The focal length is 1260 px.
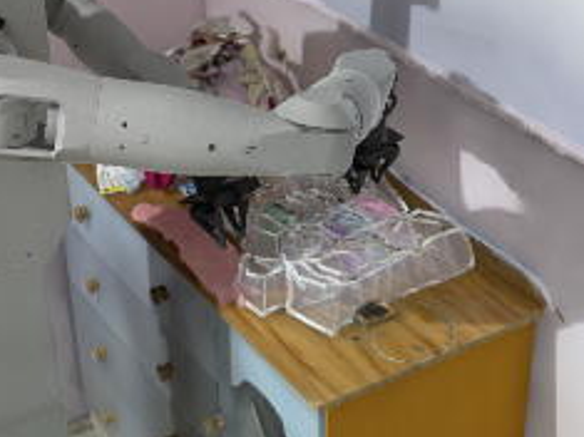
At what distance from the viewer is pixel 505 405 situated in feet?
7.548

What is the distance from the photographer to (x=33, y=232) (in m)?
1.896

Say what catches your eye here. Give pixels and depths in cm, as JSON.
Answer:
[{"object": "clear organizer", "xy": [349, 284], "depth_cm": 212.6}]

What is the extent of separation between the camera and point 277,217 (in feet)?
7.543

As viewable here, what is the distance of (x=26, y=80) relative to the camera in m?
1.563

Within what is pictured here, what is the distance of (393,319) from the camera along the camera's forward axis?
85.88 inches

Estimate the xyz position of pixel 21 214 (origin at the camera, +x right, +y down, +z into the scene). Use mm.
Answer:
(-406, -5, 1869)

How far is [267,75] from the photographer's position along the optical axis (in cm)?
262.4

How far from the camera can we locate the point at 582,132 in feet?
6.598

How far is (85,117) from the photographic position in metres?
1.575
